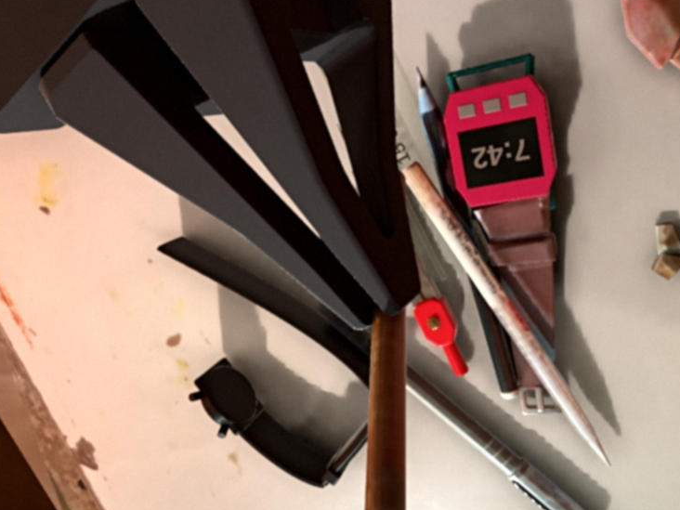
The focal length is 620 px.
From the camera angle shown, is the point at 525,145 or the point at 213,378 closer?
the point at 525,145

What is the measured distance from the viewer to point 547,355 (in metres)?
0.240

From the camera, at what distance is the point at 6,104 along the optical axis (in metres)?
0.127

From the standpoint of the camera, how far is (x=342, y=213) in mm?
119

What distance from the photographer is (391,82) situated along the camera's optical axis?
14.7 cm

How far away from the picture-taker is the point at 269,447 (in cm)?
29.1

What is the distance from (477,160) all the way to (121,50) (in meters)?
0.138

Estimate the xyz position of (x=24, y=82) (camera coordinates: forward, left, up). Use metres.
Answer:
(0.123, 0.060, 0.033)

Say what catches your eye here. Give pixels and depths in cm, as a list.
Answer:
- black wristwatch (237, 410): 28.9 cm
- pink digital watch (486, 131): 21.9 cm
- white pointed stick (422, 186): 22.9 cm
- reddish angular blocks (660, 23): 19.7 cm

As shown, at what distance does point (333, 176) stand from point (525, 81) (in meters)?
0.120

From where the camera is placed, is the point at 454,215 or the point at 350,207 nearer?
the point at 350,207

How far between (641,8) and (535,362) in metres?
0.131

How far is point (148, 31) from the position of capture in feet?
0.419

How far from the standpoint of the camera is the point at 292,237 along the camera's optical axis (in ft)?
0.418

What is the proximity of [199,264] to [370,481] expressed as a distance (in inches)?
7.33

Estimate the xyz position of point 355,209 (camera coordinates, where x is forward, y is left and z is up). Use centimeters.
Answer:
(12.3, -0.3, 0.9)

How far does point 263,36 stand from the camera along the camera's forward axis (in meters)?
0.104
